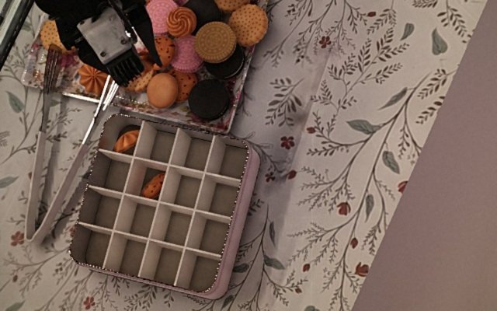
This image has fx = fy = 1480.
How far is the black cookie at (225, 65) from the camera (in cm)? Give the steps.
Physical size ~ 4.8 cm
Edges: (210, 74), (245, 54)
Apparent size = sqrt((245 - 210)**2 + (74 - 54)**2) = 40 px
Distance from the camera = focal length * physical size / apparent size = 1480 * 4.8 / 40 = 177.6 cm
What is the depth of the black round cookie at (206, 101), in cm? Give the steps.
Physical size ~ 4.9 cm
Edges: (194, 114), (223, 85)
Apparent size = sqrt((223 - 194)**2 + (114 - 85)**2) = 41 px
Distance from the camera = focal length * physical size / apparent size = 1480 * 4.9 / 41 = 176.9 cm
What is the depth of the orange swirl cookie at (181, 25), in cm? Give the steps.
Physical size ~ 3.8 cm
Edges: (181, 7), (181, 38)
Apparent size = 38 - 7 = 31 px
Distance from the camera = focal length * physical size / apparent size = 1480 * 3.8 / 31 = 181.4 cm
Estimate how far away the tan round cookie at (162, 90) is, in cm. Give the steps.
Physical size ~ 4.3 cm
Edges: (162, 73), (162, 108)
Apparent size = 108 - 73 = 35 px
Distance from the camera = focal length * physical size / apparent size = 1480 * 4.3 / 35 = 181.8 cm
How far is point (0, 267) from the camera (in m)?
1.786
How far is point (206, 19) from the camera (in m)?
1.774
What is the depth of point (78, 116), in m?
1.804
